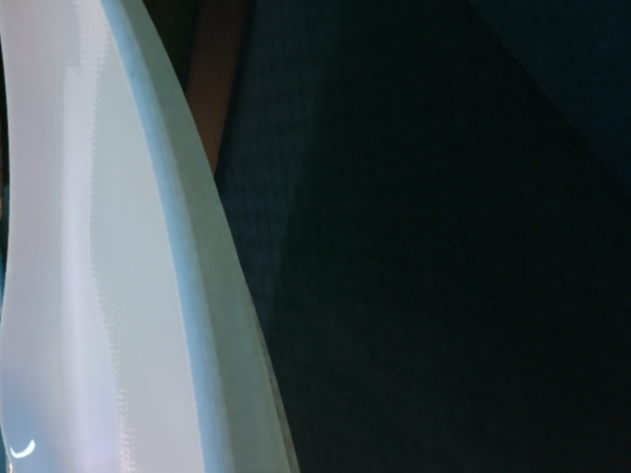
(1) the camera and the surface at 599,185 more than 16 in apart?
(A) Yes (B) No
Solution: B
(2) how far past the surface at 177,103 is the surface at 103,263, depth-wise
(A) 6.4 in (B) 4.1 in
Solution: B
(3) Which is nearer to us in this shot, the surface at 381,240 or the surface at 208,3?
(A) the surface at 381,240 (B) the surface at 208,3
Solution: A
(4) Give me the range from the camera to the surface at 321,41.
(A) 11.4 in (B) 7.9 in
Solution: A
